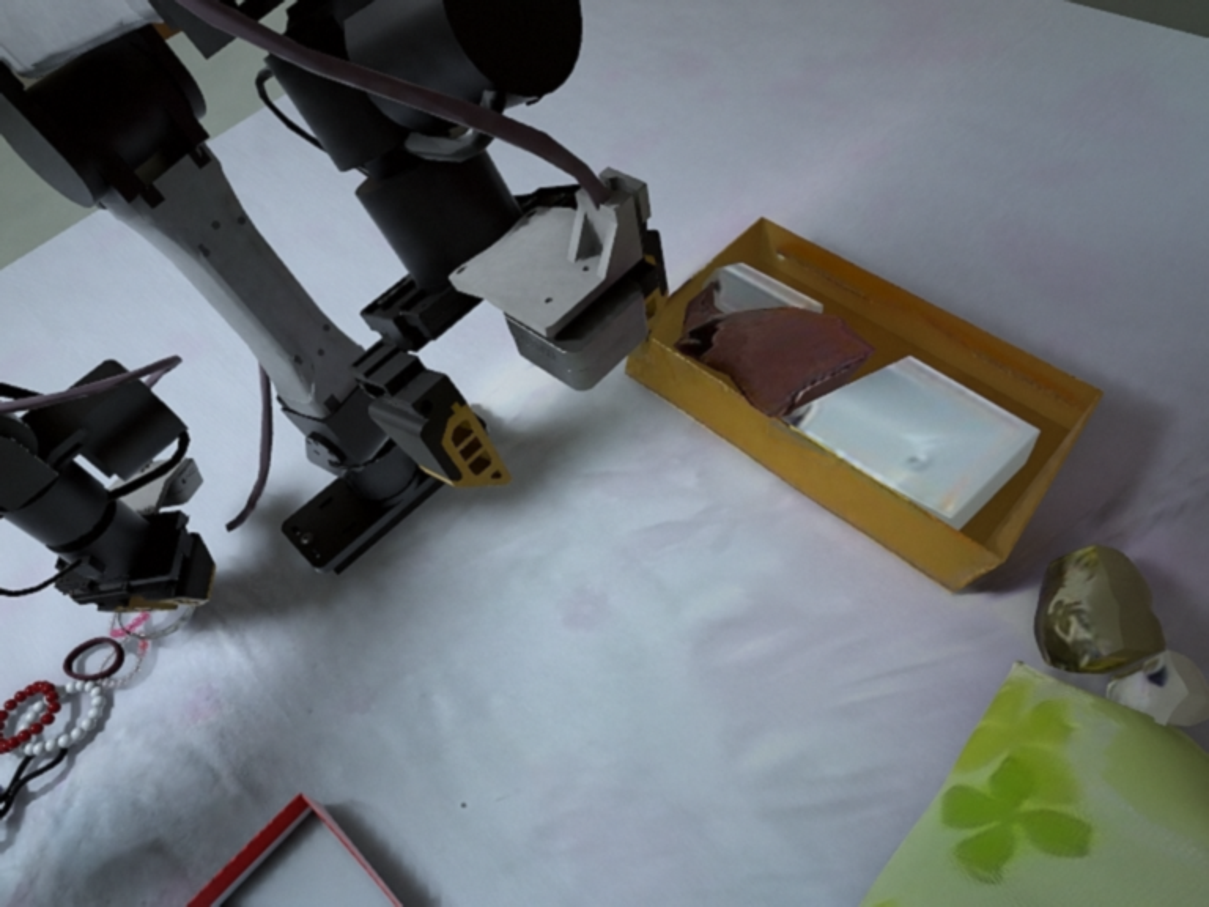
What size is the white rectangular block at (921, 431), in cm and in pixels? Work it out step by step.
Physical size ~ 14.7 cm
Endpoints: (847, 384), (1004, 483)
Size in the image = sqrt((1004 - 847)**2 + (483 - 384)**2) = 186 px
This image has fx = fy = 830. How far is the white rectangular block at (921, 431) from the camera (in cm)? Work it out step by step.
Distance = focal length * physical size / size in the image = 830 * 14.7 / 186 = 65.6 cm
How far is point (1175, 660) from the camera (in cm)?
52.4
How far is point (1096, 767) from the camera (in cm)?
48.2
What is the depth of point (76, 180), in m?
0.460
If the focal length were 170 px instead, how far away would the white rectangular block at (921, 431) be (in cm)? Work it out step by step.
Distance = focal length * physical size / size in the image = 170 * 14.7 / 186 = 13.4 cm
